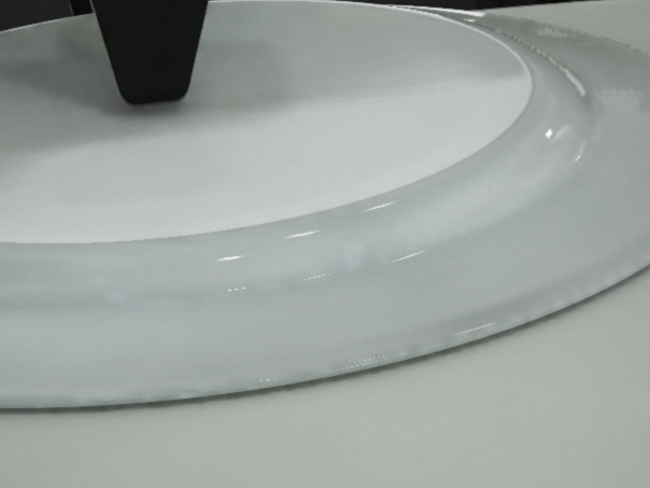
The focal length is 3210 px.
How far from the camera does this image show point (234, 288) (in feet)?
1.543

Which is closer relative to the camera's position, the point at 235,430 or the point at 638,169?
the point at 235,430

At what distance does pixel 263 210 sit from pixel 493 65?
0.073m

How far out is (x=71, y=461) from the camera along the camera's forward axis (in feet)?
1.428

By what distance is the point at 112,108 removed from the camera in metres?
0.541

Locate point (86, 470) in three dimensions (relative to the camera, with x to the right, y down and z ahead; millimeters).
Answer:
(-32, 30, 432)

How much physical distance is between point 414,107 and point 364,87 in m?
0.015

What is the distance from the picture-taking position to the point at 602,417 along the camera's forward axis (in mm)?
433

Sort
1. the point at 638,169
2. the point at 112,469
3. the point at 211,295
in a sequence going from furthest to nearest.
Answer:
the point at 638,169 > the point at 211,295 > the point at 112,469

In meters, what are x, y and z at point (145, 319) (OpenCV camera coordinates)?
(-0.026, 0.011, 0.465)

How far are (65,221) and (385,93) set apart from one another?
71mm

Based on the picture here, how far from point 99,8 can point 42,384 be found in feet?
0.318

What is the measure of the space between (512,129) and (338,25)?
0.072 m

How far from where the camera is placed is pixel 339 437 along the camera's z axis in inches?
17.12

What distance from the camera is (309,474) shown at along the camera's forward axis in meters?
0.425

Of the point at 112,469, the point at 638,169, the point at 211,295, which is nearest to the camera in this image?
the point at 112,469

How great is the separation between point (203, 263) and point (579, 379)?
6.1 centimetres

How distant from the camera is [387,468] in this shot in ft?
1.392

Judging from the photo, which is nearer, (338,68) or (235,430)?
(235,430)

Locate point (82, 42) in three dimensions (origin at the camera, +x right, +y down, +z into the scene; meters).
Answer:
(-0.044, -0.036, 0.576)

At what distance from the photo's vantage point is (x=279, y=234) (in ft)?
1.562

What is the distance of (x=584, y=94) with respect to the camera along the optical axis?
538 millimetres

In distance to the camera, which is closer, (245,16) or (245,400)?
(245,400)
